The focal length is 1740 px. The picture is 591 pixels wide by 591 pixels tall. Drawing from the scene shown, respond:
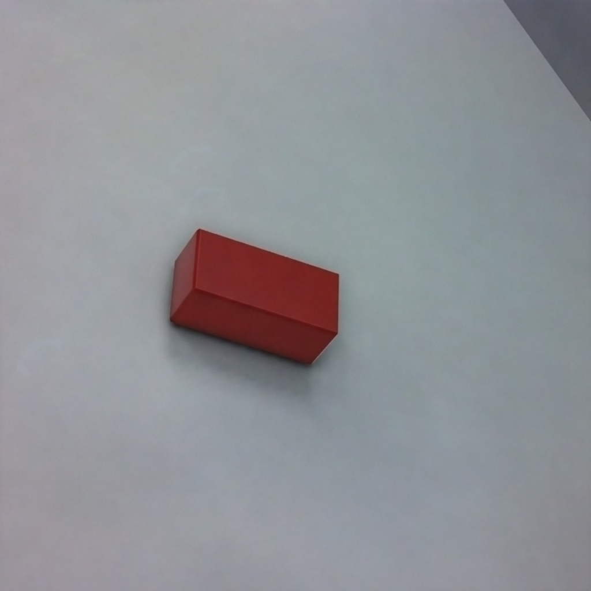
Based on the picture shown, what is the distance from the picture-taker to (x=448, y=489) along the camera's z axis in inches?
17.52

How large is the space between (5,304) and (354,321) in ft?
0.318

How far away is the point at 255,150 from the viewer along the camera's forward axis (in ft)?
1.576

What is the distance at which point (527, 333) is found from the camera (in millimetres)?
489

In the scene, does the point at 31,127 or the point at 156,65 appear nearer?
the point at 31,127

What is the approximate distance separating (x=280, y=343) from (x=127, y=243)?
46mm

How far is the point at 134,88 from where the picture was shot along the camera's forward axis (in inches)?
18.61

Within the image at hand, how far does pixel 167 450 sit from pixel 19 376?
0.128 feet

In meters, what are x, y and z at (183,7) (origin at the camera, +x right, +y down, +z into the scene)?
(-0.032, -0.082, 0.499)

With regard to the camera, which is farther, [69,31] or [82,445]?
[69,31]

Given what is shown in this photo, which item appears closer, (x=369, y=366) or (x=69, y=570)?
(x=69, y=570)

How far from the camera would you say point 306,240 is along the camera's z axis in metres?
0.470

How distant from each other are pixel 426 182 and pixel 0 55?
128 mm

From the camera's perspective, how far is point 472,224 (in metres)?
0.504

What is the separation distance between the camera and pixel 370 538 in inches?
16.74

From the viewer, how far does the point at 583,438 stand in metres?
0.476

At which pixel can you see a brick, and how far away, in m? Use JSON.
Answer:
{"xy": [281, 313], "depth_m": 0.430}

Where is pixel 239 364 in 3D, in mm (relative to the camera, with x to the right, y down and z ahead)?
(-14, 17, 437)
